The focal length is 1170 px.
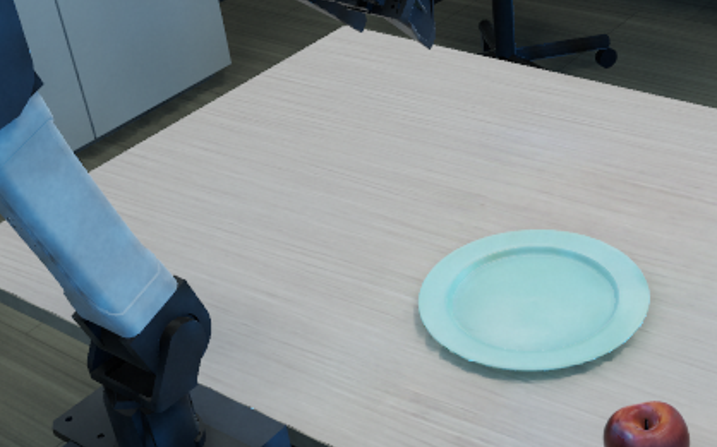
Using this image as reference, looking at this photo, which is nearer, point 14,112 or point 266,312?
point 14,112

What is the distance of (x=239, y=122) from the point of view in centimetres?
165.6

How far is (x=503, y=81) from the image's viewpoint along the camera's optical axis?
1.666 m

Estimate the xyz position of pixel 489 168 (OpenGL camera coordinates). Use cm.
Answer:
(16.5, 6.9, -146.4)

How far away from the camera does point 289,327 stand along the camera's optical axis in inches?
48.68

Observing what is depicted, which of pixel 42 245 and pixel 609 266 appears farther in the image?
pixel 609 266

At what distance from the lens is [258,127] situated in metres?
1.636

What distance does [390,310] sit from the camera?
1.239 meters

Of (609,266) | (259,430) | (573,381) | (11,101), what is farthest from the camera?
(609,266)

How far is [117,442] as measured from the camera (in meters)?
0.927

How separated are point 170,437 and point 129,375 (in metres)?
0.056

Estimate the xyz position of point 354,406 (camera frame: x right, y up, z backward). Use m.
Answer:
(-0.004, -0.175, -1.117)

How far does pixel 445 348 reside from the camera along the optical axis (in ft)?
3.848

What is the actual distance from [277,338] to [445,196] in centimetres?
31.4

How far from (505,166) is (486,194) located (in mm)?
68

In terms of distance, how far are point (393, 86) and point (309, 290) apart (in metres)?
0.498

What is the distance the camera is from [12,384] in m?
2.333
